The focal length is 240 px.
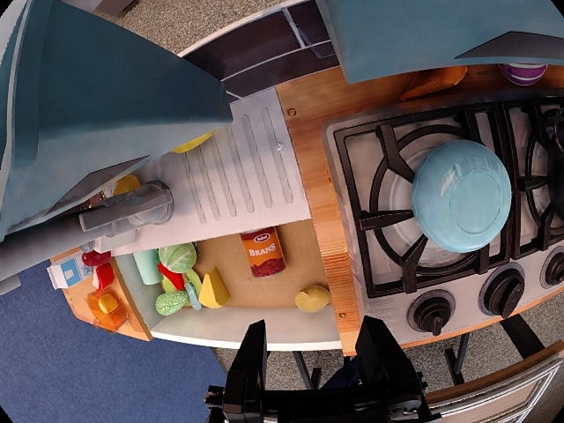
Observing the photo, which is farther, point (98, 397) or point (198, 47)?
point (98, 397)

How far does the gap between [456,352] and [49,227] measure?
1.253 meters

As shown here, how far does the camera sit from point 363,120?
15.3 centimetres

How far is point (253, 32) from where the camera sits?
0.090 metres

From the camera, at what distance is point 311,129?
17.6 centimetres

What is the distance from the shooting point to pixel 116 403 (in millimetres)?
458

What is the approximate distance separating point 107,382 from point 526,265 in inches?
39.41

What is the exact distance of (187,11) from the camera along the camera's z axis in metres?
0.674

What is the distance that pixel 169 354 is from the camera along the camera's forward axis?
0.762 m

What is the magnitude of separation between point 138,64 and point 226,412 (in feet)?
0.430

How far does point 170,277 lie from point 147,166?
0.196 meters

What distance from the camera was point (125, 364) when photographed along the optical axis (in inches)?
22.23

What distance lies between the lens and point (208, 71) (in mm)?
118

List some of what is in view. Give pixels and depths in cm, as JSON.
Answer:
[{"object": "light blue dish", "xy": [452, 182], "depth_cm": 10.6}, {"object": "can", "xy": [258, 249], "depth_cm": 26.5}, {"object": "knob", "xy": [509, 279], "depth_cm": 13.1}, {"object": "yellow fruit", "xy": [314, 297], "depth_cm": 27.1}]

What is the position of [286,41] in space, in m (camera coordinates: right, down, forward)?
(0.003, -0.094, 0.107)

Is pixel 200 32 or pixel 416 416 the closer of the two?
pixel 416 416

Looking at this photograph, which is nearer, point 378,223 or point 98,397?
point 378,223

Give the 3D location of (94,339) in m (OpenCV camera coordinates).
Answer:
(-0.589, 0.403, 0.497)
